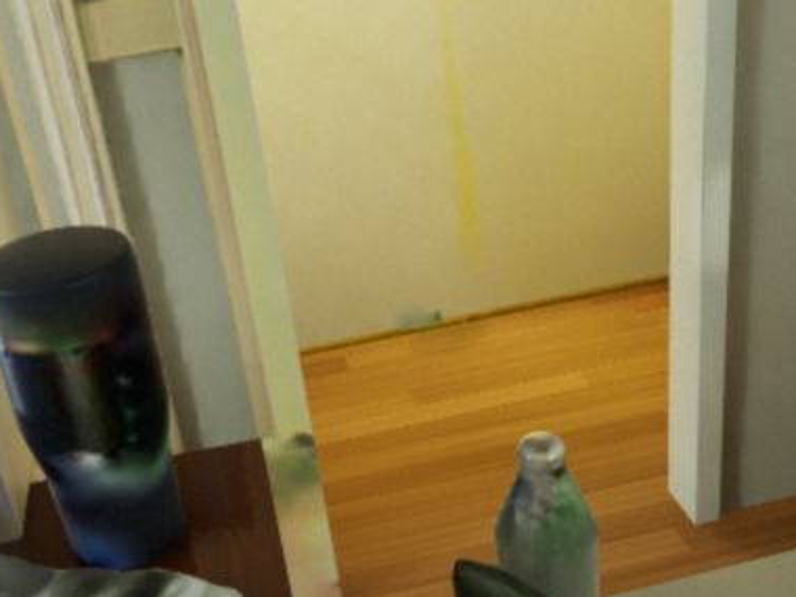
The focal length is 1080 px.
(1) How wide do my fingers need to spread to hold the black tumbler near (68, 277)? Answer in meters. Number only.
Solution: 0.082
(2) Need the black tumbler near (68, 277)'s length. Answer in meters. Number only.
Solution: 0.200
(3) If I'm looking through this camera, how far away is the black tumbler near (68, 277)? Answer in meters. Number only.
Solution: 0.540
